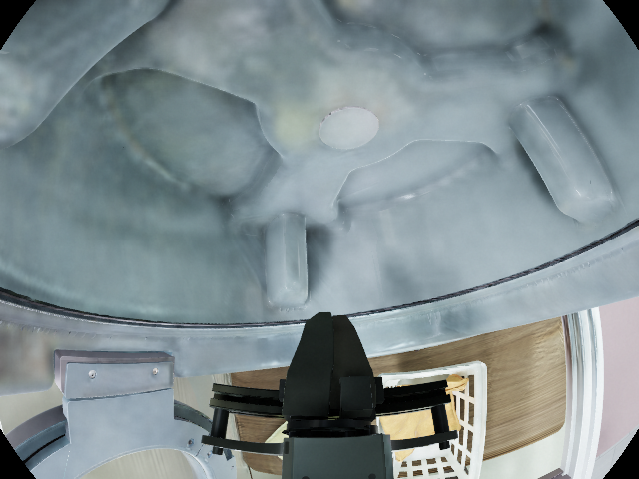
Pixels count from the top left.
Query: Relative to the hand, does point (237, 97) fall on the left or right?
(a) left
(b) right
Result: a
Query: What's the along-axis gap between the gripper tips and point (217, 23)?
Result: 10 mm
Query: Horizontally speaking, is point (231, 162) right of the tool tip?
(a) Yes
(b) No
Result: b
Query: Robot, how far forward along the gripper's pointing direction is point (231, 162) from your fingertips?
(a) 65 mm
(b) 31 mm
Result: a
